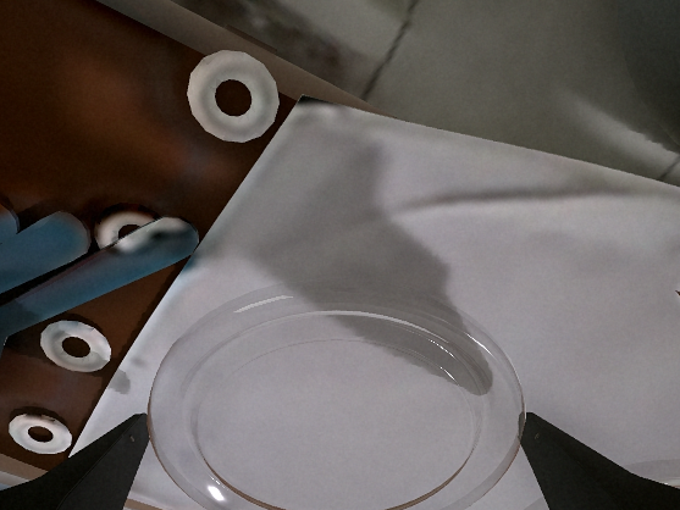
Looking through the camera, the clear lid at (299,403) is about 106 mm away.
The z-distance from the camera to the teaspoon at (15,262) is 93 mm.
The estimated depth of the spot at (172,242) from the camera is 93 mm.
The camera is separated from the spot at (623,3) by 406 mm.
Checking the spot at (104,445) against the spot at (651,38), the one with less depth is the spot at (104,445).
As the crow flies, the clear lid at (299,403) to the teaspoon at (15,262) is 61 mm.
